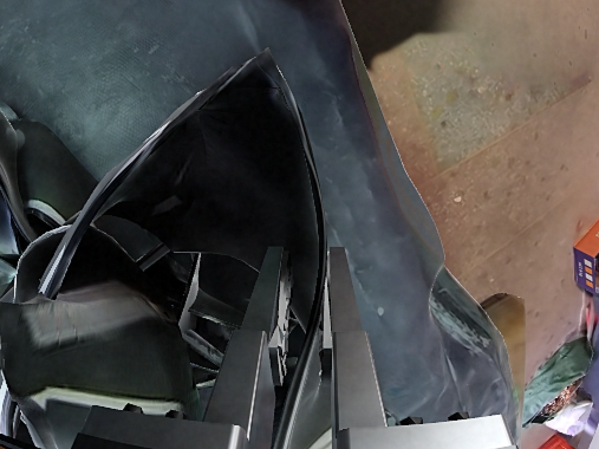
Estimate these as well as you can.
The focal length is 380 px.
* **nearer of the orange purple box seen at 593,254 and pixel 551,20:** pixel 551,20
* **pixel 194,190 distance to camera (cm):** 13
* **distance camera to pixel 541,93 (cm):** 121
